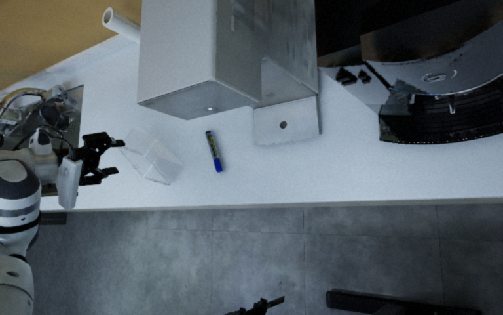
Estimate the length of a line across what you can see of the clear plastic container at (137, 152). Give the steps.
Real size ≈ 18.6 cm
Opposite edges: (127, 135), (171, 180)
Size in the image = √((171 − 127)² + (180 − 135)²) = 63 px
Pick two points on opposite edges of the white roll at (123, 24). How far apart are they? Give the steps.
Real size ≈ 5.6 cm
Opposite edges: (119, 33), (127, 16)
Size in the image = √((127 − 119)² + (33 − 16)²) = 19 px
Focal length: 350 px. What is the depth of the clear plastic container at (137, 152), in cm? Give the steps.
Distance from the camera = focal length × real size / size in the image = 350 × 18.6 / 63 = 103.3 cm
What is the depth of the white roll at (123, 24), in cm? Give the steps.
Distance from the camera = focal length × real size / size in the image = 350 × 5.6 / 19 = 103.2 cm
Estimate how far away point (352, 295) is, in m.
1.53
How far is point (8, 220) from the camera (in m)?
0.68
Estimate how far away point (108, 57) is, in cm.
138.8
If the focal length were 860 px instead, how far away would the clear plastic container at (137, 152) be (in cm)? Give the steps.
Distance from the camera = focal length × real size / size in the image = 860 × 18.6 / 63 = 253.9 cm
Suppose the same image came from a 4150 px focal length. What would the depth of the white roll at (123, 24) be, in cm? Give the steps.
Distance from the camera = focal length × real size / size in the image = 4150 × 5.6 / 19 = 1223.2 cm
